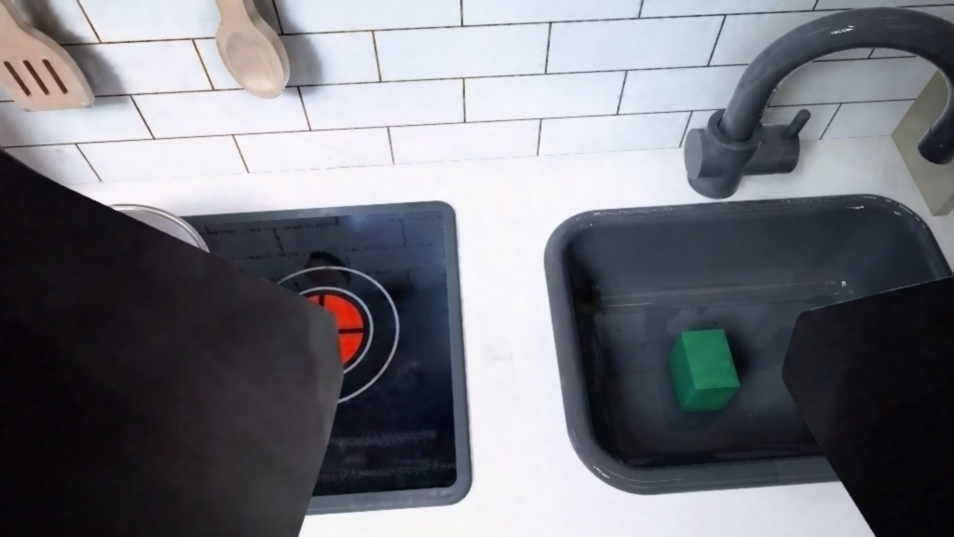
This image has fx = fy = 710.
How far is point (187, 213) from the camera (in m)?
0.461
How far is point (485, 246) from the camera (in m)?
0.444
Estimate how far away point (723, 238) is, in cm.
46.6
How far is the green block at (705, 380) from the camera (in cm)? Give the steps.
Real size ≈ 5.3 cm
Opposite edges: (694, 331), (713, 410)
Size in pixels = √((713 - 694)² + (410 - 331)²) = 81 px
Depth = focal length · real size / size in pixels = 710 · 5.3 / 81 = 46.5 cm
